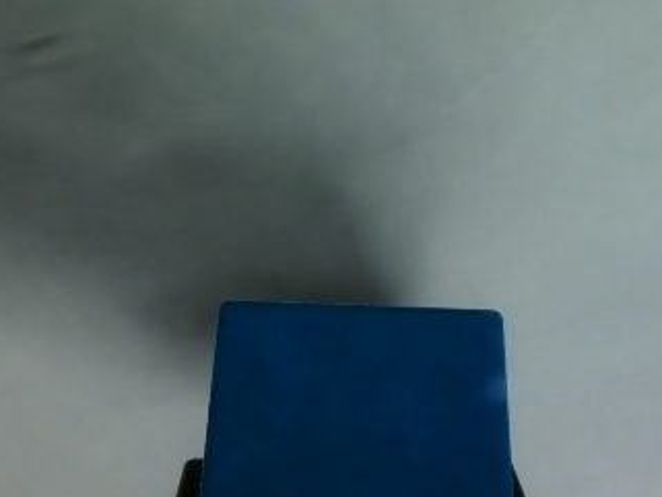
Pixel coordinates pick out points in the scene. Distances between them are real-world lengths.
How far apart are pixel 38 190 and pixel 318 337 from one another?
0.216ft

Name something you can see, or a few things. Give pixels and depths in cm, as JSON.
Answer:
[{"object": "blue cube", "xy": [304, 448], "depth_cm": 12.6}]

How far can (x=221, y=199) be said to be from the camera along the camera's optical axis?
0.164m

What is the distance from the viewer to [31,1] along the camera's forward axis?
0.444 feet

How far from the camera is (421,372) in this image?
13.2cm

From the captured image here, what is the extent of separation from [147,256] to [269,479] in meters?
0.066

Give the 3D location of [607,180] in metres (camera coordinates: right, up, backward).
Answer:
(0.060, 0.014, -0.174)

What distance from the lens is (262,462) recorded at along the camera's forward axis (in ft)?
0.409

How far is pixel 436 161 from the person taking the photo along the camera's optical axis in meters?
0.165

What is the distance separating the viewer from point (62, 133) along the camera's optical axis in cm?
15.1

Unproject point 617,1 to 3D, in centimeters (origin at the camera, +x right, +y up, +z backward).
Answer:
(5.2, 4.5, -14.9)

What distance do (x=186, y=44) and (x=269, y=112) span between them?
0.066 ft

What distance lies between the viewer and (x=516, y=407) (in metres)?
0.218

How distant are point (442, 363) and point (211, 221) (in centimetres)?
6.1

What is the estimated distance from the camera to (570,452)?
0.770 ft
